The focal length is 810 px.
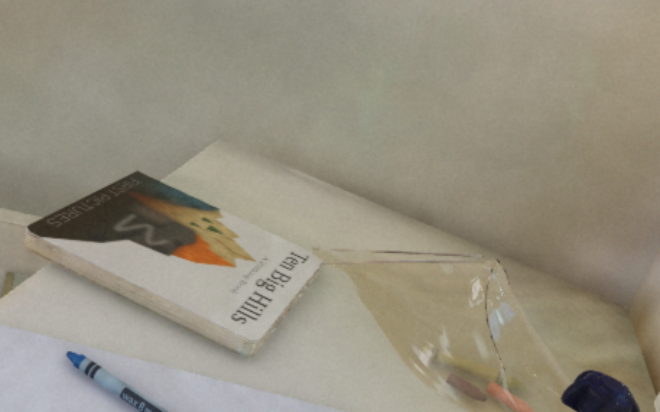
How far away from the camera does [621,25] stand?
0.766m

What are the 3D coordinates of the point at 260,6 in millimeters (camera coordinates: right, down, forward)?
(-71, -205, 828)

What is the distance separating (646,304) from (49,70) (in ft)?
2.213

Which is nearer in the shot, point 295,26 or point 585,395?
point 585,395

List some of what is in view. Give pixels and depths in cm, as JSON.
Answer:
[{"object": "book", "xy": [213, 247], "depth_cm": 62.2}, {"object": "plastic bag", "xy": [487, 338], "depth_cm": 57.4}]

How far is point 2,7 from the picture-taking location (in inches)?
34.87

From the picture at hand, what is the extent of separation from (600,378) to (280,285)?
25.8cm

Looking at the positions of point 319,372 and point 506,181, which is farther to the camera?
point 506,181

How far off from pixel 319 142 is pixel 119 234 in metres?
0.320

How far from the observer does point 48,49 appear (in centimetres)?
89.1

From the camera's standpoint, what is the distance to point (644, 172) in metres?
0.806

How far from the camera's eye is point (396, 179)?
85.9 cm

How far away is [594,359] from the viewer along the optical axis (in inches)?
28.17

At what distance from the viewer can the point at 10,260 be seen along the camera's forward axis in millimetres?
810

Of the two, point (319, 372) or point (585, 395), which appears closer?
point (585, 395)

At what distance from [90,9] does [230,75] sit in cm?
17.0

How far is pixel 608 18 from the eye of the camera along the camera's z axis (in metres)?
0.767

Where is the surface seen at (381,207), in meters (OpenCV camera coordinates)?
(0.055, 0.001, 0.866)
